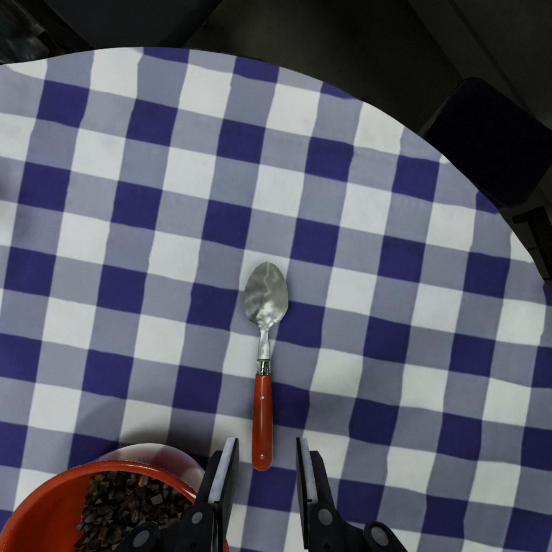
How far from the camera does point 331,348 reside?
0.661 ft

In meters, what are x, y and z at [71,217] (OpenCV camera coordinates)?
(-0.195, -0.056, 0.197)

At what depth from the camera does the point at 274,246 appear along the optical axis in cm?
20.1

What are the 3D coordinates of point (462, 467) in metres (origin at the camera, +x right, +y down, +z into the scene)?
(0.185, 0.189, 0.204)

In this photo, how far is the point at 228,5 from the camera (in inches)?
36.54

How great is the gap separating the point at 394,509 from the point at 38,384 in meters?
0.365

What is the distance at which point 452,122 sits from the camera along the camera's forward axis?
66.2 centimetres

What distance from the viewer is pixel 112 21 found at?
0.447 m

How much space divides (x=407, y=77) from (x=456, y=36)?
0.708 feet

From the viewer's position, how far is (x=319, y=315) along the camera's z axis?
201 millimetres

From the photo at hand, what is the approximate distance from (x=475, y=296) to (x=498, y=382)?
0.290ft

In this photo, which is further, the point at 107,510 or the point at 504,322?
the point at 504,322

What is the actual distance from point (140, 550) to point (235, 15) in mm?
1537

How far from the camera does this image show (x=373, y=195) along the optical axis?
203mm

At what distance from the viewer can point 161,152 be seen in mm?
199
